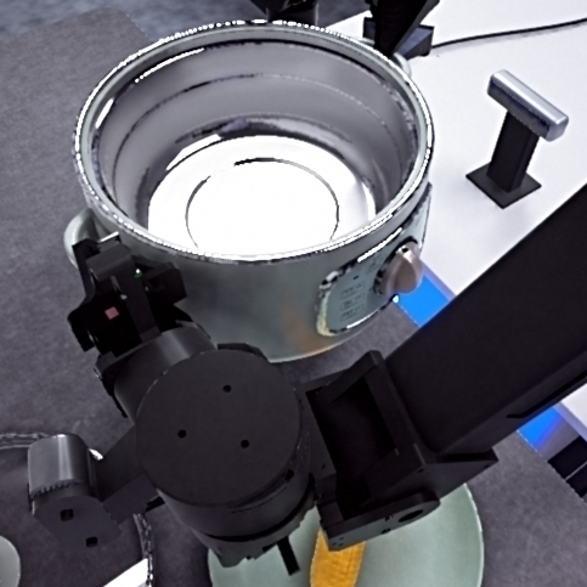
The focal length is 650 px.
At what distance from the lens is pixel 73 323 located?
1.052 ft

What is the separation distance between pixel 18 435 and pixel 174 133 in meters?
0.274

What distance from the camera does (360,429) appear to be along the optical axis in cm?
29.5

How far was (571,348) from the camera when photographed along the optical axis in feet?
0.756

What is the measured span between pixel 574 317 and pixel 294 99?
363mm

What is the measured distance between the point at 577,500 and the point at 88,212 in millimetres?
425

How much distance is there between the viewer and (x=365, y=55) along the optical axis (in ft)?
1.575

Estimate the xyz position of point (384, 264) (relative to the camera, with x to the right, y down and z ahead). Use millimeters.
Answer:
(58, -18, 408)

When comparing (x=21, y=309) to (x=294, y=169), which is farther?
(x=21, y=309)

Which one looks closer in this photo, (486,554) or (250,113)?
(486,554)

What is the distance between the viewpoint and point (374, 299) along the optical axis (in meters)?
0.434

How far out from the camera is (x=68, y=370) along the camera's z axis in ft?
1.892

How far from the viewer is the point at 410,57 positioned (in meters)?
0.531

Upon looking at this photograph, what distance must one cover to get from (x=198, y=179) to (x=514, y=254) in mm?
326

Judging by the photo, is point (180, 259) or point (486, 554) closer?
point (180, 259)

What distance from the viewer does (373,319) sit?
0.461 m

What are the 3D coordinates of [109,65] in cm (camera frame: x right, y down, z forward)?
(-22.7, -28.3, 81.9)

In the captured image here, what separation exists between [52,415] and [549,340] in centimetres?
44.3

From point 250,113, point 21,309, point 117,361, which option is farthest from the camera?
point 21,309

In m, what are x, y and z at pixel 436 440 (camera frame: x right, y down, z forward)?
(0.060, 0.062, 0.267)

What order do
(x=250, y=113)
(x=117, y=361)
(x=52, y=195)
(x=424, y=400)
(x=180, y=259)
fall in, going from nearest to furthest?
(x=424, y=400), (x=117, y=361), (x=180, y=259), (x=250, y=113), (x=52, y=195)

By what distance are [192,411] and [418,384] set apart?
0.323 ft

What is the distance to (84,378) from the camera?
572 mm
